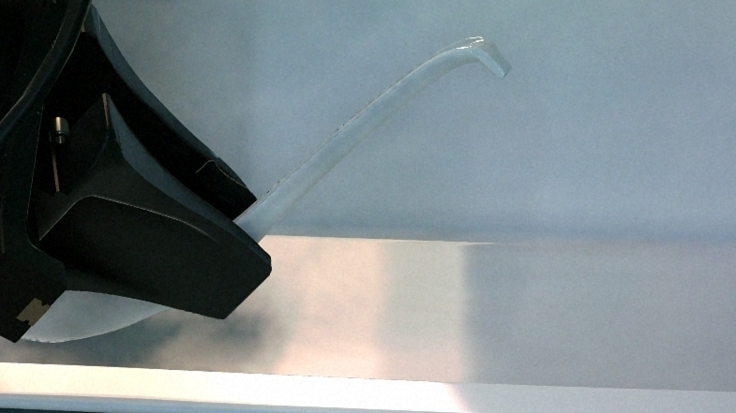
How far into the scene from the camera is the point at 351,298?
895 millimetres

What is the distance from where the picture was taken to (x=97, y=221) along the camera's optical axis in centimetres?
82.0

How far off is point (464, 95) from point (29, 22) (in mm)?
152

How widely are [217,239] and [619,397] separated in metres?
0.162

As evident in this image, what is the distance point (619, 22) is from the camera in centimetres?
88.4

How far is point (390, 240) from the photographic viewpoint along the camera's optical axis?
916 mm

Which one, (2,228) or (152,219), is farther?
(152,219)

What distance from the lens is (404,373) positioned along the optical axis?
865mm

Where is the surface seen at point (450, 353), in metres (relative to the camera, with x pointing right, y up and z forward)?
(0.021, -0.038, 0.871)

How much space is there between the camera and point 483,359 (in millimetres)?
867

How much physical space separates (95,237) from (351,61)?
0.112m

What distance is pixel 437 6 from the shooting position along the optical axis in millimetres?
893

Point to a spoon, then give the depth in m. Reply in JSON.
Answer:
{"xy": [340, 147], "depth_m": 0.832}

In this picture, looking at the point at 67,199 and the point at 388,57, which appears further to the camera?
the point at 388,57

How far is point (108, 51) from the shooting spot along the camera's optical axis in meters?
0.829

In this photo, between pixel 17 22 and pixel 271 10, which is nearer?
pixel 17 22

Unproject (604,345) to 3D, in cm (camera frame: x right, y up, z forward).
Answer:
(6.1, -3.6, 86.8)

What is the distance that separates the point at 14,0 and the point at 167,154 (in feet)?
0.219
